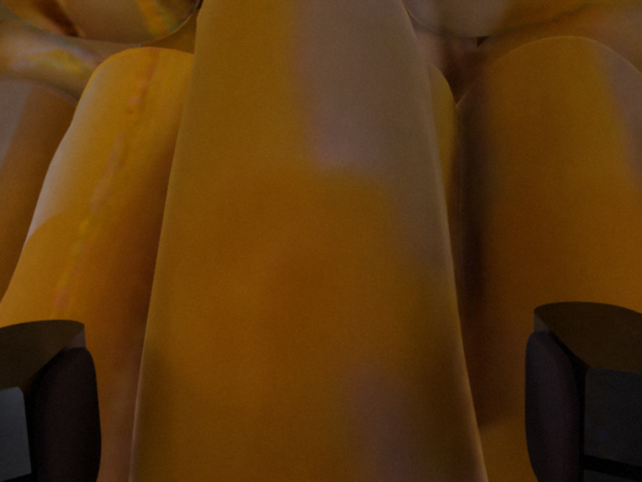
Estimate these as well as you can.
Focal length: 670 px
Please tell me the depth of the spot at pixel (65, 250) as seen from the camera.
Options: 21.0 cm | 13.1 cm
21.0 cm
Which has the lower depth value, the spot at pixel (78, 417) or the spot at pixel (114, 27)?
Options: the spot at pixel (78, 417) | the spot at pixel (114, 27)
the spot at pixel (78, 417)
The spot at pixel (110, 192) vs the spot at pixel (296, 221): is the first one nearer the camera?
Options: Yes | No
No
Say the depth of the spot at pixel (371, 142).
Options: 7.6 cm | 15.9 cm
15.9 cm
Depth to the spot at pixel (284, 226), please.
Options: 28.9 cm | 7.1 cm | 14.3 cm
14.3 cm
